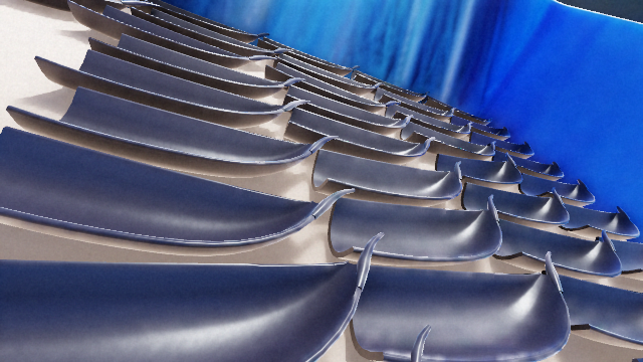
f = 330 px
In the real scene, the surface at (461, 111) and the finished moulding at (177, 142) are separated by 35.6 centimeters, point to point.
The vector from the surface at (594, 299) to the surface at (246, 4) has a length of 31.1 centimeters.
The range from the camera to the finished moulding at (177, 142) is 13.1 centimeters.
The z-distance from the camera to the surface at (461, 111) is 39.5 centimeters.
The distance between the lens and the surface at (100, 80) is 12.3 centimeters.
